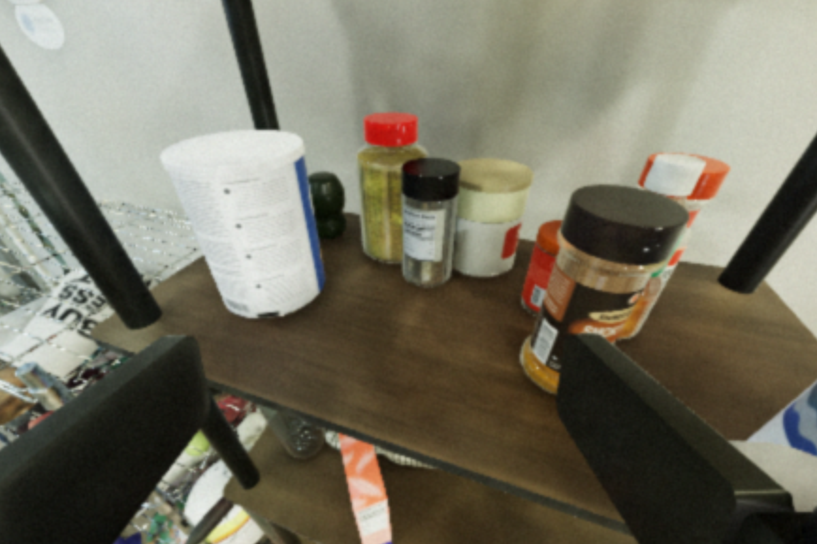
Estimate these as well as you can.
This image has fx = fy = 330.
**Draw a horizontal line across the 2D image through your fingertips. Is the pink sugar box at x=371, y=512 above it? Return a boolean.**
False

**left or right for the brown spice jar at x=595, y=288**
right

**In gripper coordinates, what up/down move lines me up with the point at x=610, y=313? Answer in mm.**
down by 35

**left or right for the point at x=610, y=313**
right

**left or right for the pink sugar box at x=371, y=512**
left

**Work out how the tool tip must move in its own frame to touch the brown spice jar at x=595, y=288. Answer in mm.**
right by 112, down by 20 and forward by 96

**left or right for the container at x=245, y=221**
left

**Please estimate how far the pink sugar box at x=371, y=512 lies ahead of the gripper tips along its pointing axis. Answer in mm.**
180

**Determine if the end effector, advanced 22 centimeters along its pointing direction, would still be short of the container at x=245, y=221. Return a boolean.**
False

